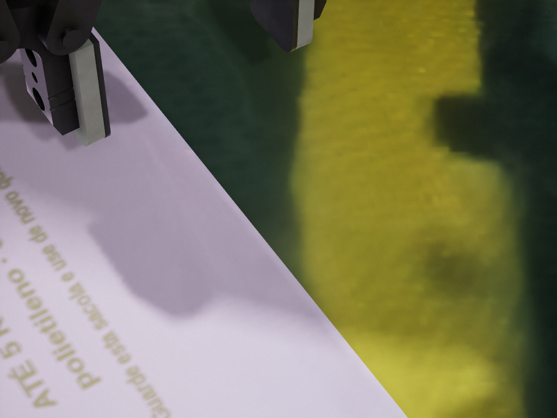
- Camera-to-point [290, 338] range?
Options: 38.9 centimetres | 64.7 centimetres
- 38.9 centimetres
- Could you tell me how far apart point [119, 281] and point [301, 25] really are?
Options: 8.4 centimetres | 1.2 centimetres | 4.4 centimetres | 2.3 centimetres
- 8.4 centimetres
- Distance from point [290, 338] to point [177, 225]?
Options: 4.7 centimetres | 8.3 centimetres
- 4.7 centimetres
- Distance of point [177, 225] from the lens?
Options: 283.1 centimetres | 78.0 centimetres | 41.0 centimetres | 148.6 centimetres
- 41.0 centimetres
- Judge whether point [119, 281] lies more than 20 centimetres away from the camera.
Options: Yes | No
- Yes
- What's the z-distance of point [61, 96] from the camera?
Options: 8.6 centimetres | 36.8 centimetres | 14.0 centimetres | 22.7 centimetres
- 36.8 centimetres
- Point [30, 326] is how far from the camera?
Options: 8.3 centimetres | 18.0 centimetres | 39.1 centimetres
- 39.1 centimetres
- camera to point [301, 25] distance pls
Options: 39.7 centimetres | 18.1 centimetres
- 39.7 centimetres
